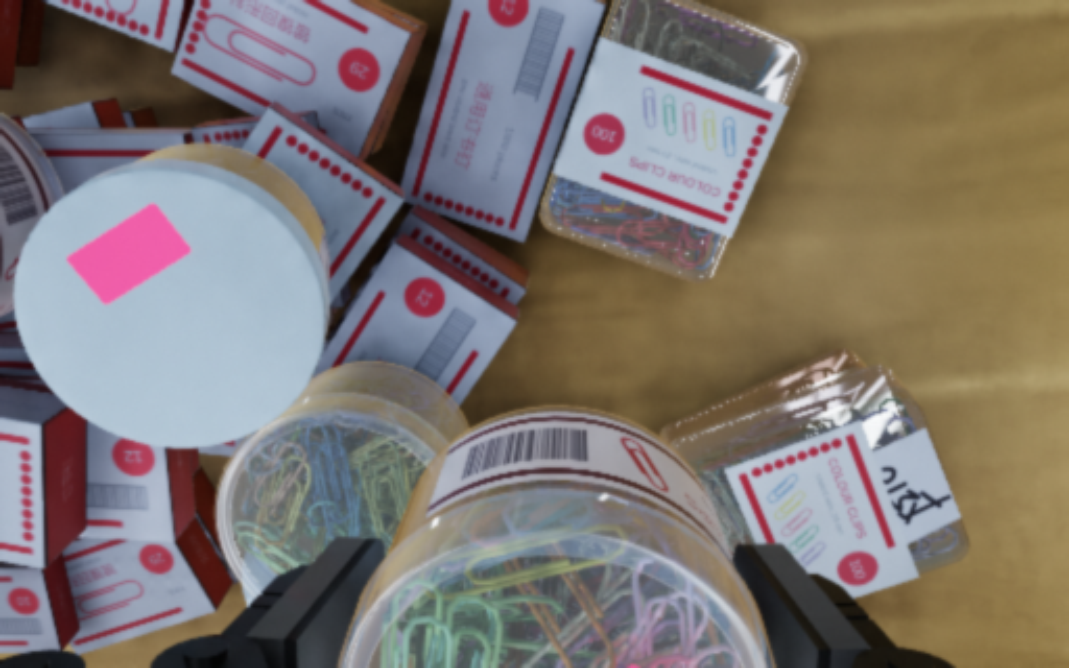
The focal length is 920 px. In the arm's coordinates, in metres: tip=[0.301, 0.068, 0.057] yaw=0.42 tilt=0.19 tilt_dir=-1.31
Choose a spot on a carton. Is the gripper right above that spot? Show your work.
Carton: pixel (347, 220)
Going straight down, the gripper lands at: (559, 561)
Gap right in the image ≈ -0.055 m
Gap up in the image ≈ 0.040 m
Image right, in the arm's axes = (cos(yaw), sin(yaw)) = (cos(0.42), sin(0.42)) = (0.913, 0.408)
Image up, in the arm's axes = (-sin(yaw), cos(yaw)) = (-0.408, 0.913)
Move = gap right * image right + gap up * image up = -0.055 * (0.913, 0.408) + 0.040 * (-0.408, 0.913) = (-0.067, 0.014) m
Target = tip + move = (0.301, 0.068) + (-0.067, 0.014) = (0.234, 0.082) m
Distance to move = sqrt((-0.067)^2 + 0.014^2) = 0.068 m
Lined up (within 0.02 m)? 0.068 >= 0.02, so no
